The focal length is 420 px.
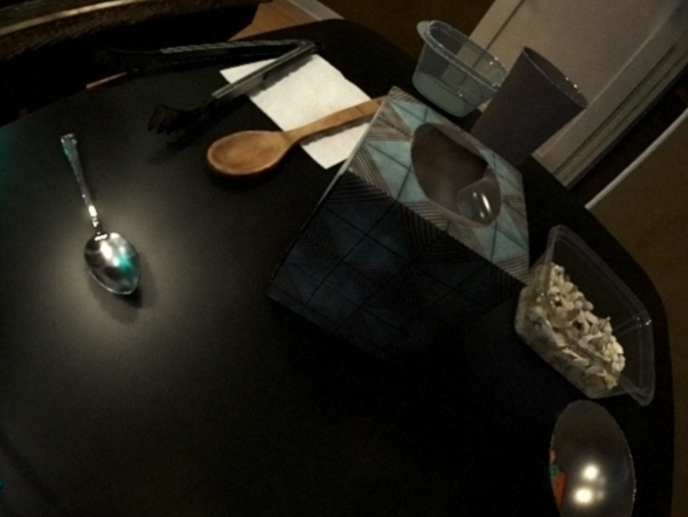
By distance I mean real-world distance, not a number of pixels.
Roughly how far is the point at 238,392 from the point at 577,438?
0.954 feet

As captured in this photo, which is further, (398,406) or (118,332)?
(398,406)

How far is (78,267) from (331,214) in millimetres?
168

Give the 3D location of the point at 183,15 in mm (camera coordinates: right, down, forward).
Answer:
(-198, -296, 427)

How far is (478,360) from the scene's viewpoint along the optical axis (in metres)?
0.342

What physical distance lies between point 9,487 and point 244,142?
31.3 cm

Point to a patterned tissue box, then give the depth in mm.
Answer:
(433, 235), 201 mm

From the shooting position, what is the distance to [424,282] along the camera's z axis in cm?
22.7

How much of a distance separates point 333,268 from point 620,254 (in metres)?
0.628

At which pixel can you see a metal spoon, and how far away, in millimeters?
(116, 255), 247 millimeters

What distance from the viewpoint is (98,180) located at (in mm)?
272

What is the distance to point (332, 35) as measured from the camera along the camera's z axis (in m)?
0.577

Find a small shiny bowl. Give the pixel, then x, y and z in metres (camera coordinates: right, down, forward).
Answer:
(584, 457), at (0.216, 0.182, 0.304)

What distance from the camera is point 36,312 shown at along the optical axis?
20.4 centimetres

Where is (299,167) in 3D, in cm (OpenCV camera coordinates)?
(-4.1, -8.3, 37.6)

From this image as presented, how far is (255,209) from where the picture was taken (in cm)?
32.5

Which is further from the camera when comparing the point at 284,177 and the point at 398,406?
the point at 284,177

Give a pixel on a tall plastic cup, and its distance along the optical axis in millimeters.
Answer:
(528, 104), 375 millimeters

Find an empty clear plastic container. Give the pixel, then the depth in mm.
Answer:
(472, 73), 510 mm

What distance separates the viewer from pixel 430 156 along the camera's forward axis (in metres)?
0.296

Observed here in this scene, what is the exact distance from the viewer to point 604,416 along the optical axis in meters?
0.296

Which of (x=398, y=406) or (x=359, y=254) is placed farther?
(x=398, y=406)
